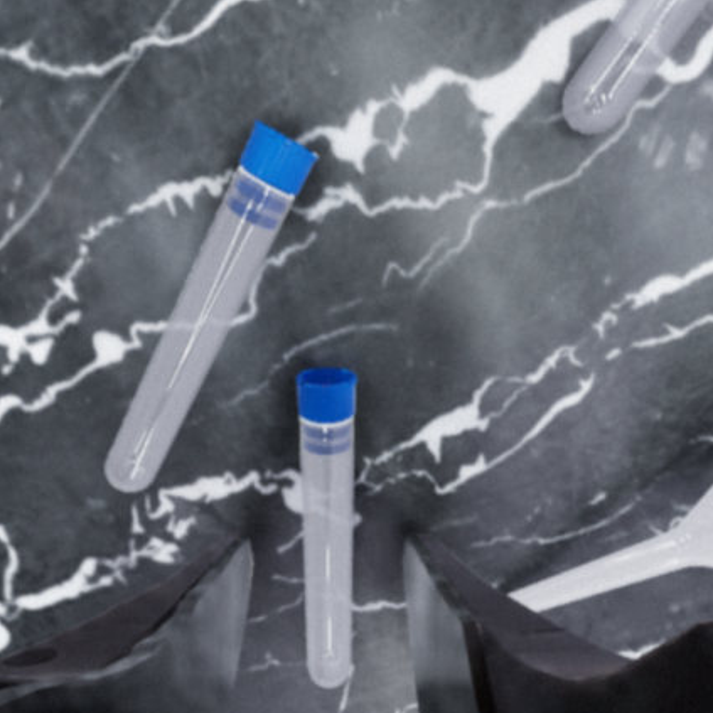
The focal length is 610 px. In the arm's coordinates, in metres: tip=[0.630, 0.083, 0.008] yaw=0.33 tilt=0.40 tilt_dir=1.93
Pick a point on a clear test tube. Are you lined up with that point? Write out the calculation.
Clear test tube: at (651, 14)
Spot straight below the gripper: (330, 505)
Error right in the image: about 0.054 m
Error up in the image: about 0.102 m
Image right, in the arm's axes = (cos(yaw), sin(yaw)) = (cos(0.33), sin(0.33)) = (0.946, 0.324)
Image up, in the arm's axes = (-sin(yaw), cos(yaw)) = (-0.324, 0.946)
Move = error right * image right + error up * image up = 0.054 * (0.946, 0.324) + 0.102 * (-0.324, 0.946) = (0.018, 0.114) m
Target = tip + move = (0.630, 0.083) + (0.018, 0.114) = (0.648, 0.197) m
Length of the move = sqrt(0.018^2 + 0.114^2) = 0.115 m
Lined up (within 0.02 m)? 0.115 >= 0.02, so no
